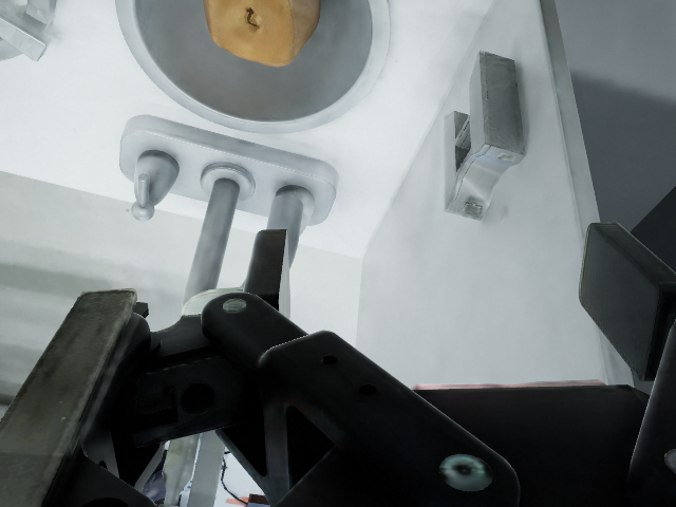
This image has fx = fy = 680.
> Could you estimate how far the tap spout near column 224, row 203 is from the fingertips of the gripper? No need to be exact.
approx. 31 cm
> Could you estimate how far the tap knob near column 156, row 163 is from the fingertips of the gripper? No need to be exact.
approx. 34 cm
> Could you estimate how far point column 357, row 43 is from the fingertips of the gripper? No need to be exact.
approx. 30 cm
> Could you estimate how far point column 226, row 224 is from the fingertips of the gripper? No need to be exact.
approx. 30 cm
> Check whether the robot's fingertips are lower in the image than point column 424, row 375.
no
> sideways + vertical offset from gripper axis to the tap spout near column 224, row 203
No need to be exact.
left 9 cm, down 9 cm
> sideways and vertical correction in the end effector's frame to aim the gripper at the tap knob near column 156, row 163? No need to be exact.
left 14 cm, down 6 cm
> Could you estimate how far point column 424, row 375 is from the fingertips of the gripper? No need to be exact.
approx. 19 cm
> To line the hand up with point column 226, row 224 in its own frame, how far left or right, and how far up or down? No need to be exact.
left 9 cm, down 10 cm
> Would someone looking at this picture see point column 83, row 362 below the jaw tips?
yes
